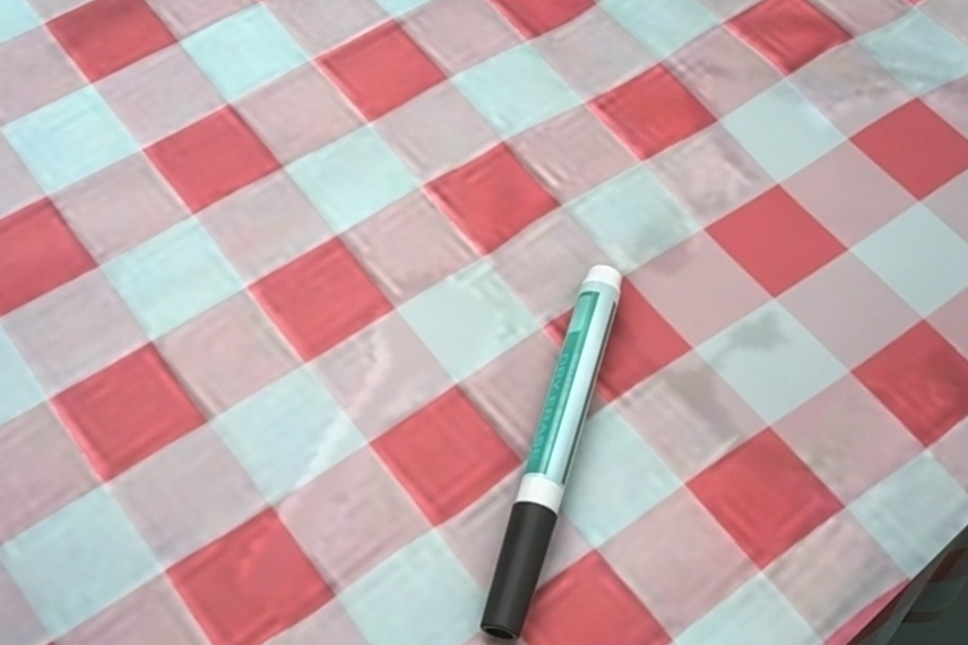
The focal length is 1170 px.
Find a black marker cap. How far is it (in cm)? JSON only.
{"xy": [513, 567], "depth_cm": 38.3}
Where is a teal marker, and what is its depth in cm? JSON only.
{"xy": [578, 376], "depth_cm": 41.6}
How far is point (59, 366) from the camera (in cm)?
42.3
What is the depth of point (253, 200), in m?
0.461
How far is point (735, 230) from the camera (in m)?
0.468
